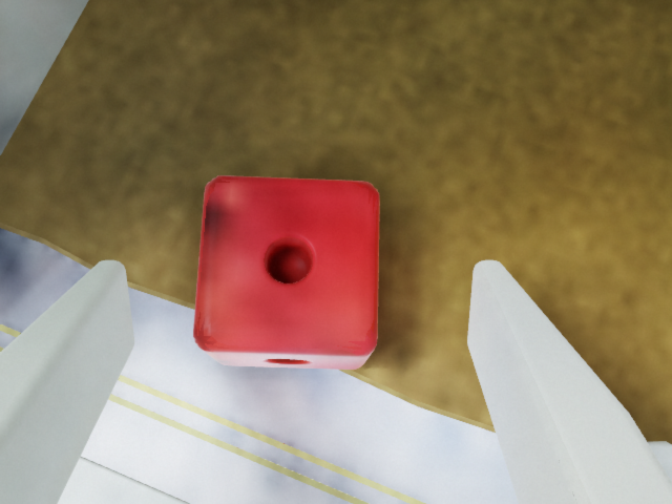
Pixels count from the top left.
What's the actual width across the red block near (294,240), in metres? Approximately 0.034 metres.
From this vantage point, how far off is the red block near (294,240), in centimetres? 14.0 centimetres.
